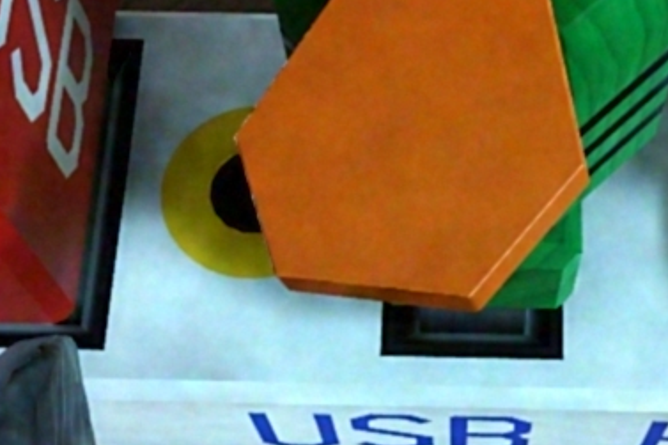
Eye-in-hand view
how much further forward from the fingertips to the spot at (x=211, y=176)
=> 7.2 cm
Need the left-right offset of the spot at (x=211, y=176) wrt the fingertips.
=> 3.0 cm to the left
